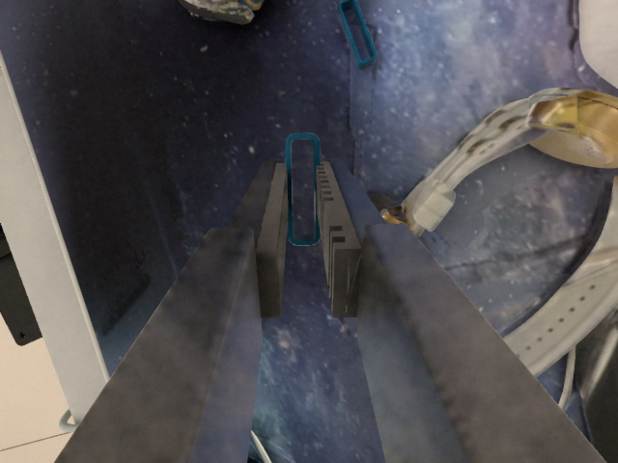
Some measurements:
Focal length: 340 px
which farther the white cable at (572, 352) or the white strap watch at (548, 115): the white cable
measured depth of the point at (176, 415): 2 cm
camera-to-point at (348, 69) distance: 17 cm
